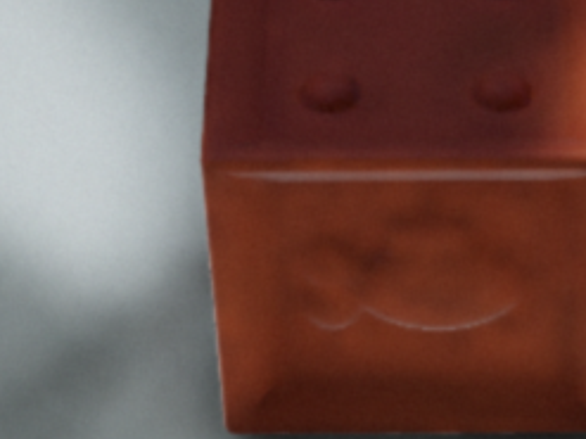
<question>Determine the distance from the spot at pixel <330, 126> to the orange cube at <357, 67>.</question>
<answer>0.5 inches.</answer>
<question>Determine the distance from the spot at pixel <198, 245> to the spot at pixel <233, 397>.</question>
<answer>1.5 inches.</answer>
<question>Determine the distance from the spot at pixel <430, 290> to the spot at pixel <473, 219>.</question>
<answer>0.5 inches.</answer>
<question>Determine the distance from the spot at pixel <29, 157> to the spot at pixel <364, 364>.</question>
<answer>2.9 inches.</answer>
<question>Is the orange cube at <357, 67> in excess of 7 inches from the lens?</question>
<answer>Yes.</answer>
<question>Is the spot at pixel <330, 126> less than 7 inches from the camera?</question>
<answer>No.</answer>
